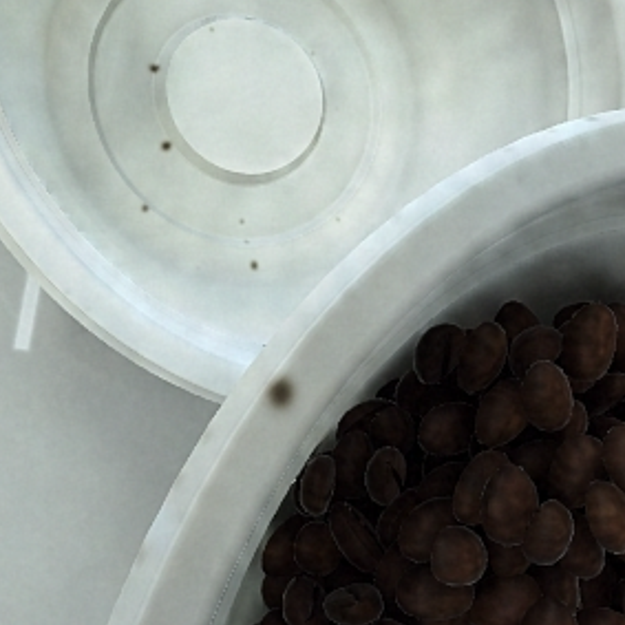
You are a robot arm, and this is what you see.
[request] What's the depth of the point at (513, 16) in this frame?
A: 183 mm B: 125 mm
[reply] A
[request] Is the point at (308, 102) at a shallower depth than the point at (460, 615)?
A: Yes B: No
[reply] B
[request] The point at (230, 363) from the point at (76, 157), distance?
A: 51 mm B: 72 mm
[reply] B
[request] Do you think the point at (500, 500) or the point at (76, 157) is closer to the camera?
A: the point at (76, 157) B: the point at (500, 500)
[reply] B
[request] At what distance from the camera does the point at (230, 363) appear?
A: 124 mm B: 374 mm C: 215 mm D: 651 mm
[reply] A
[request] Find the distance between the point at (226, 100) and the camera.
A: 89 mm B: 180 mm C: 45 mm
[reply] B
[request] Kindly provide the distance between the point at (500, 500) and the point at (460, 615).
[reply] 18 mm
